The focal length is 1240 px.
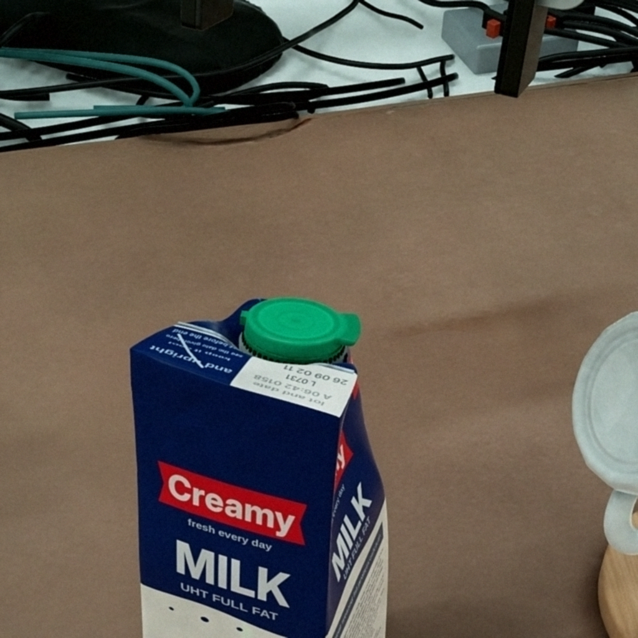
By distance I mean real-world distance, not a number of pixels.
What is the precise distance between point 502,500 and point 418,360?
0.354 feet

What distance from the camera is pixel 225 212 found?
787mm

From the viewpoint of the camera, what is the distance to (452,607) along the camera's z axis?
554 mm

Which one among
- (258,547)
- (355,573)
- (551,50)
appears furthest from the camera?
(551,50)

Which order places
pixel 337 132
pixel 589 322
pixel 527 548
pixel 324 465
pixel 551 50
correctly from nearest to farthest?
pixel 324 465
pixel 527 548
pixel 589 322
pixel 337 132
pixel 551 50

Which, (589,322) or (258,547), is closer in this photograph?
(258,547)

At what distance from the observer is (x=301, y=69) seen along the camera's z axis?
94.8 cm

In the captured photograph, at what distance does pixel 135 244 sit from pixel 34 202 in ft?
0.262

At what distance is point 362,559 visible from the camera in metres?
0.435

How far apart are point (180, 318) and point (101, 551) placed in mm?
171

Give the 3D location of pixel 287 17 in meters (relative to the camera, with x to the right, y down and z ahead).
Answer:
(-0.026, -0.246, 1.016)

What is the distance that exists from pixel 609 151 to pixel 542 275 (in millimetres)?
159

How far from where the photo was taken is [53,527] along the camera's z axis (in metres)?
0.581

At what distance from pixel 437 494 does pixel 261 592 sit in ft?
0.717

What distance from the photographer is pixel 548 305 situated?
72.5 cm

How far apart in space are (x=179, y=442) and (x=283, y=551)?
48 mm

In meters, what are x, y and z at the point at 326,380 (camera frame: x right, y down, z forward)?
(0.002, 0.018, 0.365)

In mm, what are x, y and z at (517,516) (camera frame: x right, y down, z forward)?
(95, 95, 597)

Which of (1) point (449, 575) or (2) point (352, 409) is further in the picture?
(1) point (449, 575)

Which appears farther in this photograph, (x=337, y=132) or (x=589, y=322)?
(x=337, y=132)

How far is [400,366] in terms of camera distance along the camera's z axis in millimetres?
679

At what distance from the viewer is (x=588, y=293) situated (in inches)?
28.95

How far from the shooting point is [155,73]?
0.896m
